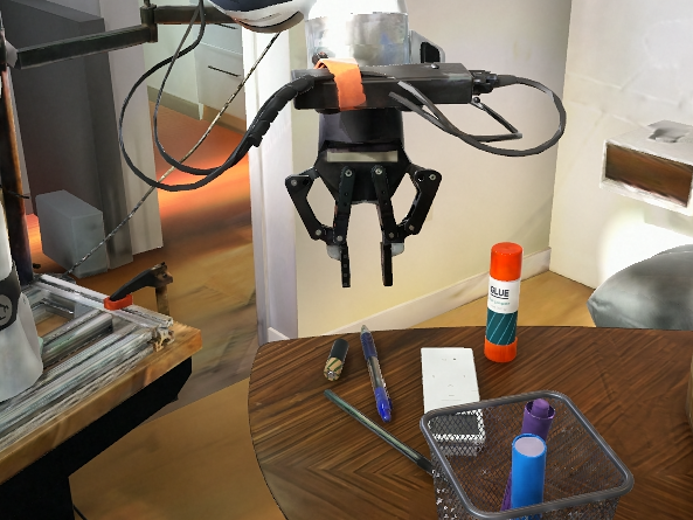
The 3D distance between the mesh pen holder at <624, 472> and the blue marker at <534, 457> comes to 2 inches.
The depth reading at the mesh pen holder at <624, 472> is 20 inches.
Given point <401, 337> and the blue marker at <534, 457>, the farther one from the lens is point <401, 337>.
